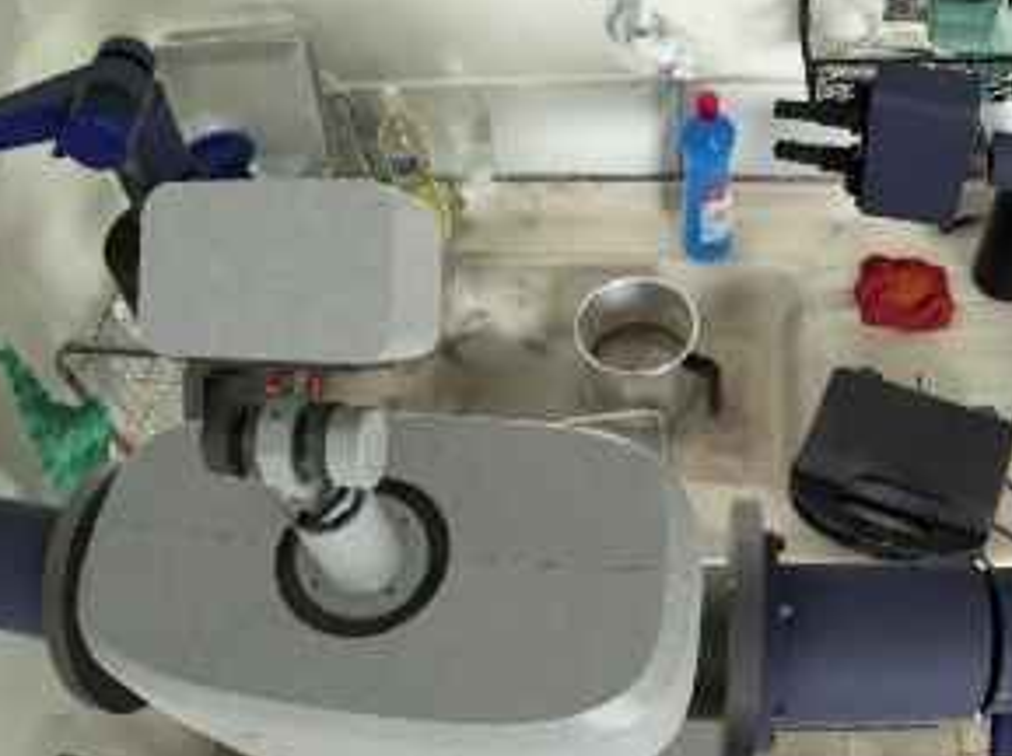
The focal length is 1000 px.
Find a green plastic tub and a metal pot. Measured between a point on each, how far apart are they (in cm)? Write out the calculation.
Green plastic tub: at (996, 26), depth ≈ 105.4 cm
Metal pot: at (656, 334), depth ≈ 129.0 cm
Difference in the image plane ≈ 52.6 cm
Depth difference = 129.0 − 105.4 = 23.6 cm
Distance = √(difference in the image plane² + depth difference²) = √(52.6² + 23.6²) = 57.7 cm
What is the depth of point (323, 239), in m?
0.363
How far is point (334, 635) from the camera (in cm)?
45.5
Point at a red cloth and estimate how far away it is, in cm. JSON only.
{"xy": [919, 302], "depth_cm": 118.6}
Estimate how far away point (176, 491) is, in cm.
51.0
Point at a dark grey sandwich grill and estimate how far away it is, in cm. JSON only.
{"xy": [912, 470], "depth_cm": 96.6}
